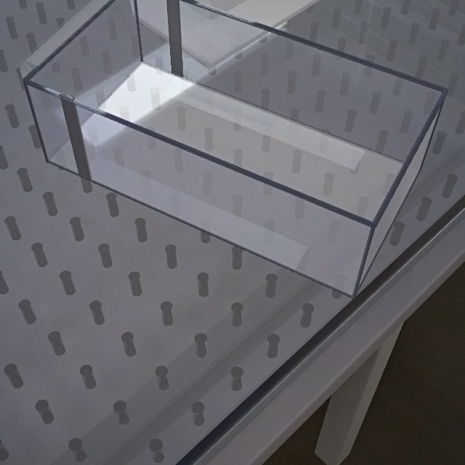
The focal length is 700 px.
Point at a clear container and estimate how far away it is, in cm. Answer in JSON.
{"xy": [179, 88], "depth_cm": 44.4}
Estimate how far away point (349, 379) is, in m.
0.85
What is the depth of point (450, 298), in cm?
125.4
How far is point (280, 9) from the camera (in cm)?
49.3
